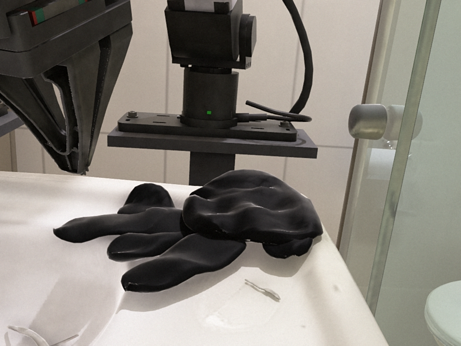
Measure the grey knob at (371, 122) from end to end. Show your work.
Actual size ≈ 2.8 cm
Edges: (348, 122), (387, 122)
Size in pixels = 387 - 348 = 39 px
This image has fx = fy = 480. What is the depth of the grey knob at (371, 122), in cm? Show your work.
Depth = focal length · actual size / size in pixels = 480 · 2.8 / 39 = 34.5 cm
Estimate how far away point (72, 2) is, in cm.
16.8
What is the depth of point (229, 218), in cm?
26.6
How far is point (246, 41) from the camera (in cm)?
48.8
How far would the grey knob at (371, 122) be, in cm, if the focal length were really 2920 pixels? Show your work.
Depth = focal length · actual size / size in pixels = 2920 · 2.8 / 39 = 209.6 cm
